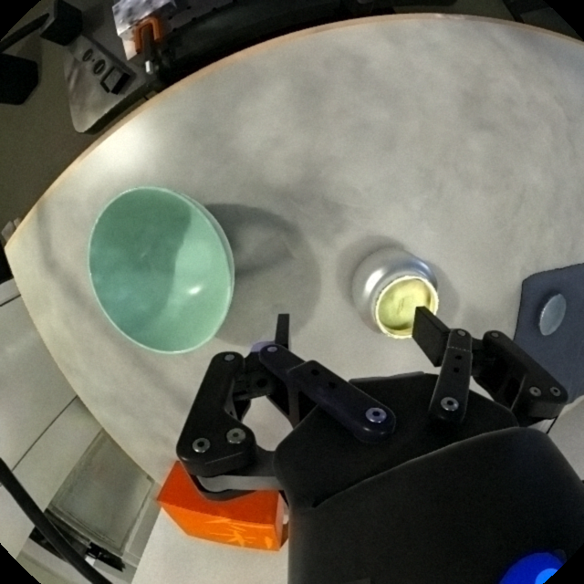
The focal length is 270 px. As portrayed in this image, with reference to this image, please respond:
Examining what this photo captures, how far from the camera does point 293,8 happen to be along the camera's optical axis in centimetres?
16.9

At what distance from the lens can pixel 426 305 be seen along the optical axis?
219 millimetres

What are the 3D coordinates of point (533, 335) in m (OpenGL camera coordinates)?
(0.351, -0.063, -0.270)

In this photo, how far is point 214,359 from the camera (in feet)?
0.35

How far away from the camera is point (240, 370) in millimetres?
103

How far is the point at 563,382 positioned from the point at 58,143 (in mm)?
2123

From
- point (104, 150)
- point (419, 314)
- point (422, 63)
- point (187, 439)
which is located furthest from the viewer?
point (104, 150)

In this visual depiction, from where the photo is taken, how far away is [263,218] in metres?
0.25

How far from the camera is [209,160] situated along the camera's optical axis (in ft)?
0.76

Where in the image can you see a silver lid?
(550, 320)

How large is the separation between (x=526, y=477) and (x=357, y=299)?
21.3 centimetres

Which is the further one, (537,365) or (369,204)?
(369,204)

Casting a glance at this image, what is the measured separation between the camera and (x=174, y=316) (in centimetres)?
26.5

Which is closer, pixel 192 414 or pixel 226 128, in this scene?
pixel 192 414

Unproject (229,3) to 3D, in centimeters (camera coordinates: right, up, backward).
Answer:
(-6.9, 31.7, -16.0)

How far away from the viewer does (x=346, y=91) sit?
0.20 m

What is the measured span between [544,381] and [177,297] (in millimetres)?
308

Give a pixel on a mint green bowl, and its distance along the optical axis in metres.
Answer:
(170, 277), 0.273 metres

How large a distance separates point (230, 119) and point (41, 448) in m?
1.99

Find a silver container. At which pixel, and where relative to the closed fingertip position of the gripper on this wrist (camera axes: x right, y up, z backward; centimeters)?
(375,295), offset (3.0, 1.4, -4.5)
